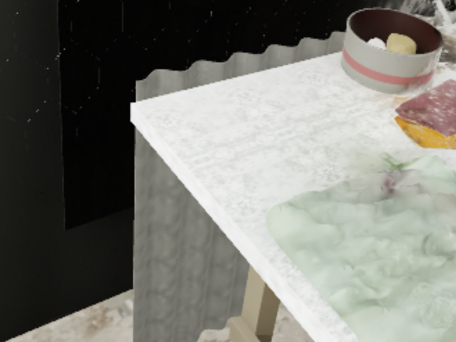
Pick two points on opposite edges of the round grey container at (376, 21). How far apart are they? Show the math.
Real span ≈ 16.3 cm
Edges: (344, 40), (437, 63)
Span in pixels = √((437 − 344)² + (63 − 40)²) = 96 px
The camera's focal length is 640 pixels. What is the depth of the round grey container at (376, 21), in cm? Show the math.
Depth = focal length × real span ÷ span in pixels = 640 × 16.3 ÷ 96 = 108.7 cm
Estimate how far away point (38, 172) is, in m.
1.348
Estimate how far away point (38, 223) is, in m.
1.426
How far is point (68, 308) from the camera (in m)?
1.649
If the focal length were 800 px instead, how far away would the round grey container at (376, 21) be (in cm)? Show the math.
Depth = focal length × real span ÷ span in pixels = 800 × 16.3 ÷ 96 = 135.8 cm
